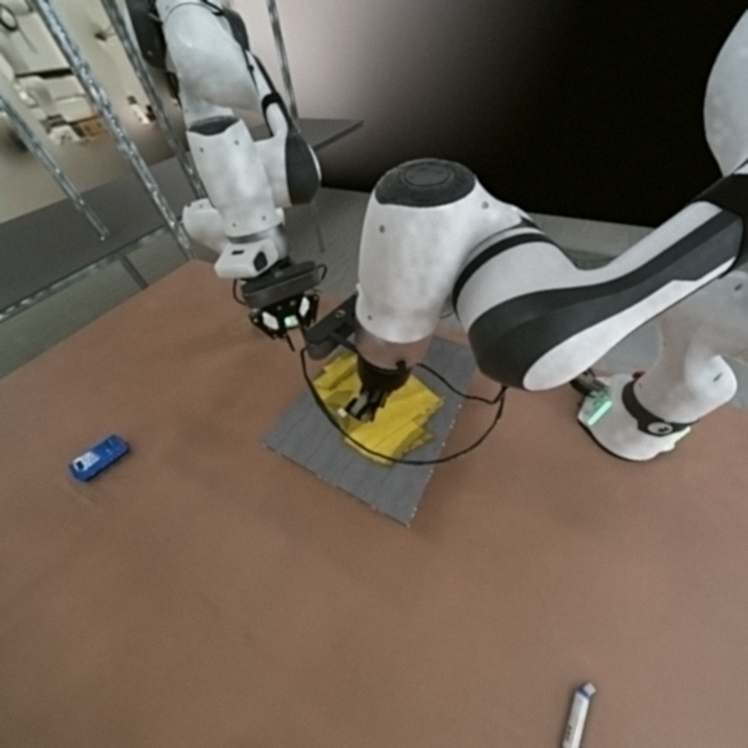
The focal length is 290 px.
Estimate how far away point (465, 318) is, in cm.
25.5
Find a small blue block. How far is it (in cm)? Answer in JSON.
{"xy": [84, 470], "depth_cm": 69.0}
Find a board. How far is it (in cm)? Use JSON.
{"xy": [393, 499], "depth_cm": 55.6}
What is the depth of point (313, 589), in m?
0.550
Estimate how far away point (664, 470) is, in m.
0.645
